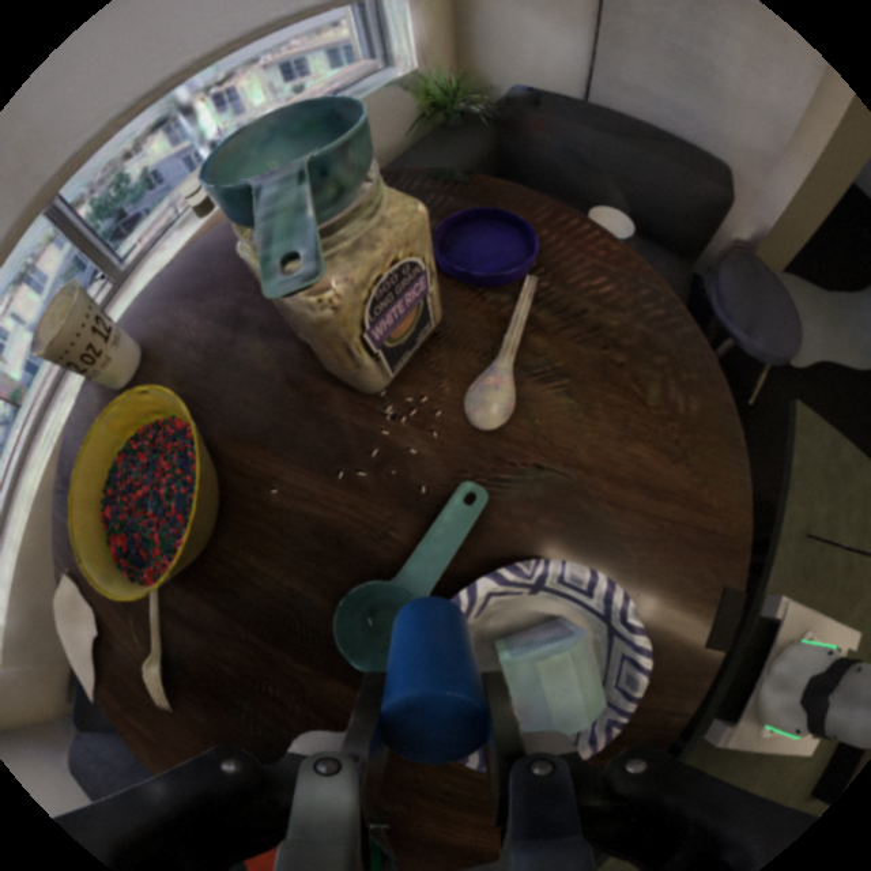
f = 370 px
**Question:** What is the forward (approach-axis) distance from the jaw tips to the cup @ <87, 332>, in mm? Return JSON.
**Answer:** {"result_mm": 146}

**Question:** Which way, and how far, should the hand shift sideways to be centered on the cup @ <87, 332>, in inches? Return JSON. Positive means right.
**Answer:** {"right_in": -14}

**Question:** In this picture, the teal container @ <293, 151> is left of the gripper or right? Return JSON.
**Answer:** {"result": "left"}

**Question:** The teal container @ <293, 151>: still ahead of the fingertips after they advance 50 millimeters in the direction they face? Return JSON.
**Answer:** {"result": true}

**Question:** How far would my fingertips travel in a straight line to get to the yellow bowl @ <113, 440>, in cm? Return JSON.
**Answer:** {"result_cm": 35}

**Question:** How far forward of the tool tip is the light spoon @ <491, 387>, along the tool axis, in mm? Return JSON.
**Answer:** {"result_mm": 172}

